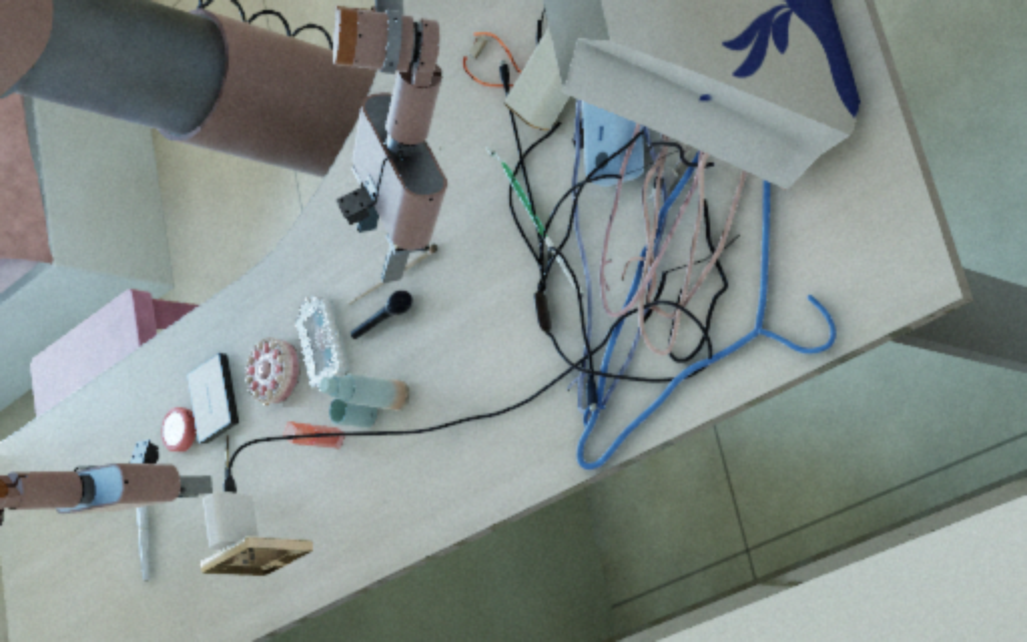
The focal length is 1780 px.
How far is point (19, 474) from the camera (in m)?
2.027
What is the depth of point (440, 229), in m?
2.048
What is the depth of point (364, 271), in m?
2.131
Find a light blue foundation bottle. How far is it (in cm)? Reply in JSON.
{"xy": [372, 394], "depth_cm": 200.5}
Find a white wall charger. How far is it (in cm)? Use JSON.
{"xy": [223, 532], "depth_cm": 182.2}
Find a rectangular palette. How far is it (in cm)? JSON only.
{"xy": [215, 376], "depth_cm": 228.2}
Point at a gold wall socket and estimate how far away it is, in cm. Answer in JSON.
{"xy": [267, 560], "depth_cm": 191.2}
